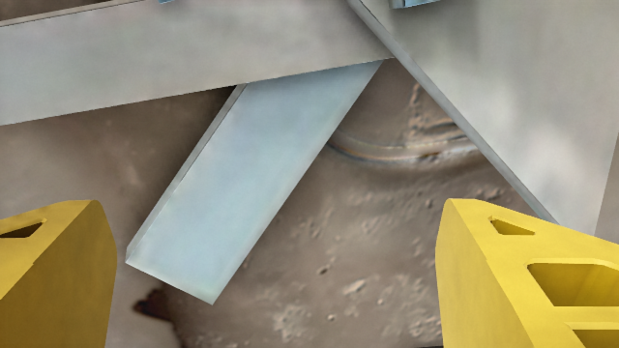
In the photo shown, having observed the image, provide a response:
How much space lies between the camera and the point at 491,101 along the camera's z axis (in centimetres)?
22.2

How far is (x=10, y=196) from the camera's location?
0.876ft

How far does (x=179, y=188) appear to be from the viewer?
0.840 feet

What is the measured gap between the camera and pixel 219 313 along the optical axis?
1.063ft

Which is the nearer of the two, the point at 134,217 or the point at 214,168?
the point at 214,168

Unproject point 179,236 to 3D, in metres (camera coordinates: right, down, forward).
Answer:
(-0.064, 0.030, 0.267)

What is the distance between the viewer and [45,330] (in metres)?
0.066

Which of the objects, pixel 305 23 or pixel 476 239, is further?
pixel 305 23

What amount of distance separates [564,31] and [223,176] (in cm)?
15.9

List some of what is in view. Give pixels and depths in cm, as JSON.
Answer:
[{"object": "pale blue-grey plank", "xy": [184, 237], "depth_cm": 26.8}]

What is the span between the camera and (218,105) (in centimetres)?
26.8

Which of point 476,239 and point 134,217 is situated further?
point 134,217

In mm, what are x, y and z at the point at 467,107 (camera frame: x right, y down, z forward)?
(64, -27, 220)

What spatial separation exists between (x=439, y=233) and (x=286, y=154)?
0.176 meters

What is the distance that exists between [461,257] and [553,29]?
177mm

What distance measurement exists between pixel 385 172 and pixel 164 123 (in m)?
0.121

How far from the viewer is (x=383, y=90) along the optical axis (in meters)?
0.282

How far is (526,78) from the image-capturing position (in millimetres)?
222
